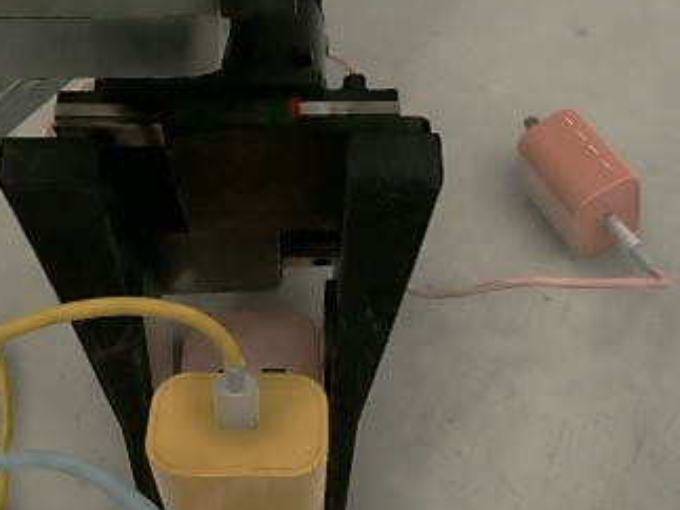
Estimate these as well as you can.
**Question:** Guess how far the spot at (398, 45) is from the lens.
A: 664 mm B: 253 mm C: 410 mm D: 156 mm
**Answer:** C

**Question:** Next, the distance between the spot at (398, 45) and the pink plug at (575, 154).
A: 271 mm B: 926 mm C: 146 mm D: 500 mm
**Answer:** C

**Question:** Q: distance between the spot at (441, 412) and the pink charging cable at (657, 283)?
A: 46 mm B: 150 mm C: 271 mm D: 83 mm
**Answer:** D

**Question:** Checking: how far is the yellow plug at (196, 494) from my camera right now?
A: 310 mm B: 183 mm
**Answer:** B

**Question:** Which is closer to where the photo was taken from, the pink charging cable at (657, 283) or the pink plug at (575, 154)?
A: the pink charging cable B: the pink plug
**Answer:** A

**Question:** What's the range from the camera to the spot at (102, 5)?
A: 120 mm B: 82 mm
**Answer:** A

